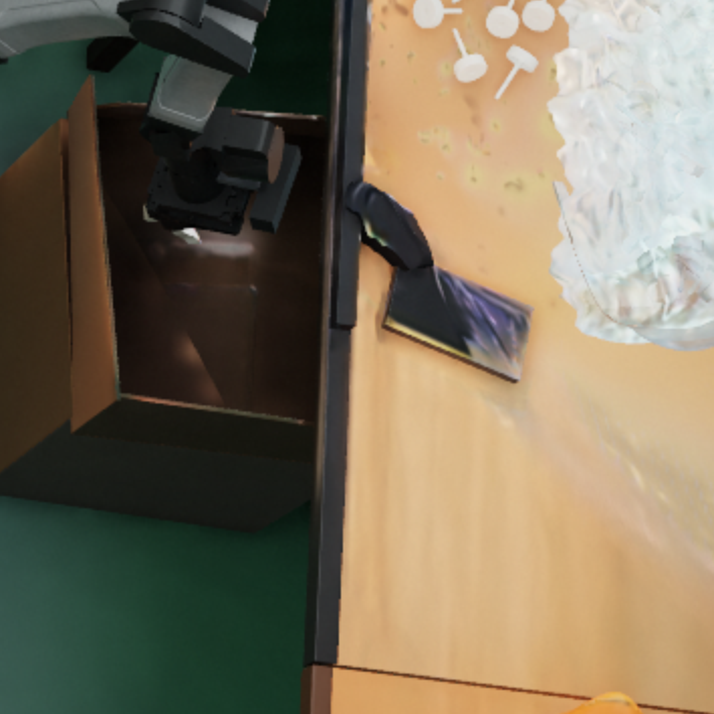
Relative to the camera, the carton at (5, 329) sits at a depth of 4.55 m.
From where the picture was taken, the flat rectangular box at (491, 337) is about 4.24 m away.
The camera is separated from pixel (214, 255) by 4.42 m.
